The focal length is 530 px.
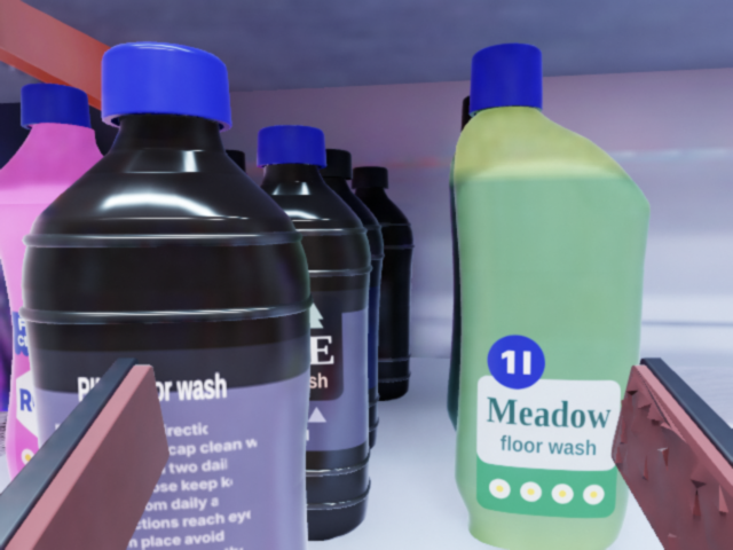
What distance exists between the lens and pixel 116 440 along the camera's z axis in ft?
0.266

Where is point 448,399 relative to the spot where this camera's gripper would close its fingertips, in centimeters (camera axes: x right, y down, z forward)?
(4.9, 5.5, 24.7)

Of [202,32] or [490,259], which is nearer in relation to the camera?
[490,259]

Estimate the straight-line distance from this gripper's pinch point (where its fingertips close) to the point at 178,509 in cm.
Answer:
6.8

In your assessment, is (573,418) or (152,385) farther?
(573,418)

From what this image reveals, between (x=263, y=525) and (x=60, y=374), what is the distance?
0.063 meters

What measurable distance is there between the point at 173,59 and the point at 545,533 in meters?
0.236

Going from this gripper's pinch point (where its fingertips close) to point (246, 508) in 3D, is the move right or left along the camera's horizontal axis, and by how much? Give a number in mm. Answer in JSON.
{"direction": "left", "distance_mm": 34}

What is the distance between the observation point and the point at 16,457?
0.917 feet

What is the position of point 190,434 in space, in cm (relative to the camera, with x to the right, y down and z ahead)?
(-4.2, 3.8, 12.9)

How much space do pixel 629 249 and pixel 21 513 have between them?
0.221 m

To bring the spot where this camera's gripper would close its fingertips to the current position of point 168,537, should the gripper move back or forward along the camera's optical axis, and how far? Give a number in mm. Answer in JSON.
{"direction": "forward", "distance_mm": 33}

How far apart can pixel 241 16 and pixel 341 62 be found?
5.06 inches

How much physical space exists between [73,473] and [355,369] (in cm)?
17.8

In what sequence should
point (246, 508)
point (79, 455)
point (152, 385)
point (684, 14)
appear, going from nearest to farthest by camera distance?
point (79, 455), point (152, 385), point (246, 508), point (684, 14)

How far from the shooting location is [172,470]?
0.426ft

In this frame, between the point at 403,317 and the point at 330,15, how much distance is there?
23.5 cm

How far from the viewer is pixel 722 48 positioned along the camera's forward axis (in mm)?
458

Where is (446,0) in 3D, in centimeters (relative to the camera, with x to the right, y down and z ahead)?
(5.3, -18.2, 35.5)

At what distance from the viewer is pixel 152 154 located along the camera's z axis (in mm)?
134

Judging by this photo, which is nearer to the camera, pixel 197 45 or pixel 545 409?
pixel 545 409

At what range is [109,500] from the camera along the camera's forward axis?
0.079 metres

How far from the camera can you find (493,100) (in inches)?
8.95

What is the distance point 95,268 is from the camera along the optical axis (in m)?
0.124

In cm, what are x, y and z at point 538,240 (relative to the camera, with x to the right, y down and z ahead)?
(7.2, -1.5, 22.2)

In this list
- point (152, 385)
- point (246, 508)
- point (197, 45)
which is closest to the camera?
point (152, 385)

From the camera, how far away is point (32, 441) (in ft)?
0.902
